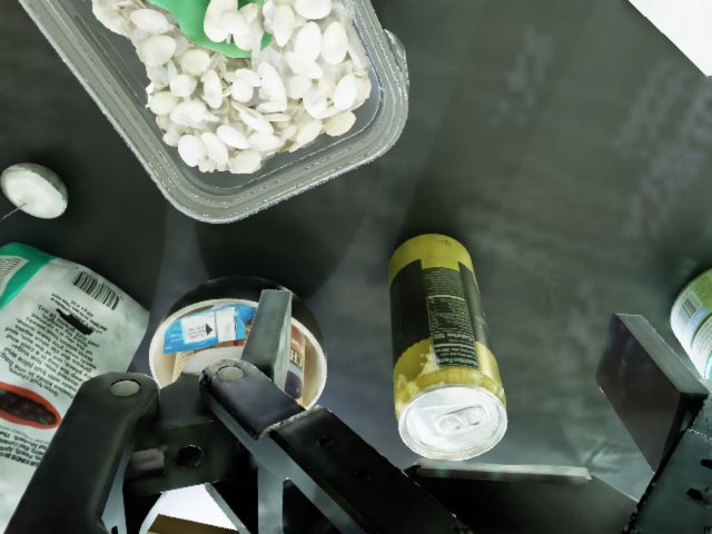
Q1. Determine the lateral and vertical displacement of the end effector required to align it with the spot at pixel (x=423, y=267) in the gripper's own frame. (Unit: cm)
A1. right: 1.6 centimeters; down: 6.9 centimeters

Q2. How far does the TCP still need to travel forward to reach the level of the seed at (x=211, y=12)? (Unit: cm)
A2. about 16.1 centimeters

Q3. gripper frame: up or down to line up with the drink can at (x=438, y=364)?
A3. down

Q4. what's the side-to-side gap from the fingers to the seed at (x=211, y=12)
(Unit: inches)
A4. left: 3.7 inches

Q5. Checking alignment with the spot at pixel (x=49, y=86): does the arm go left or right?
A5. left

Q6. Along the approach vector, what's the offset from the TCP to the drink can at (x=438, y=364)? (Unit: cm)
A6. about 10.3 centimeters

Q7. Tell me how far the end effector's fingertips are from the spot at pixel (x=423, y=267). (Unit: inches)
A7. about 7.9 inches

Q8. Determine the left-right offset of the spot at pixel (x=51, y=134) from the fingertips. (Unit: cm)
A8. left: 21.2 centimeters

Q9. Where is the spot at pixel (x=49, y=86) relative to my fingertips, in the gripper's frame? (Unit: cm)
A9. left: 20.5 centimeters; up: 3.5 centimeters; forward: 21.6 centimeters

